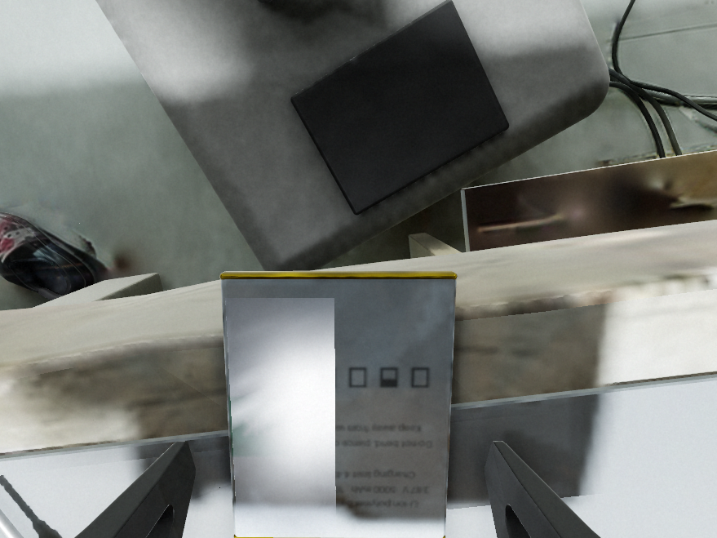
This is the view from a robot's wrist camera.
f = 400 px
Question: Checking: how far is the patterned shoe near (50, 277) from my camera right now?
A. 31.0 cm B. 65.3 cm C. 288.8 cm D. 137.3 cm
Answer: B. 65.3 cm

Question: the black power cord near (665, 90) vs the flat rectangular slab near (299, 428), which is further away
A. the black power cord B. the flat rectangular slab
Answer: A. the black power cord

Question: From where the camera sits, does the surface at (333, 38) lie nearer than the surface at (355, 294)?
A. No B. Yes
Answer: A. No

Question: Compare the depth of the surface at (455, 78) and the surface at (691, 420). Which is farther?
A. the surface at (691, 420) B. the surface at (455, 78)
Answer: B. the surface at (455, 78)

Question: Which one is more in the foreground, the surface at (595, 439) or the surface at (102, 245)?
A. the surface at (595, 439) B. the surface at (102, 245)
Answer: A. the surface at (595, 439)

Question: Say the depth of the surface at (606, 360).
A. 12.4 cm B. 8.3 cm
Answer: A. 12.4 cm

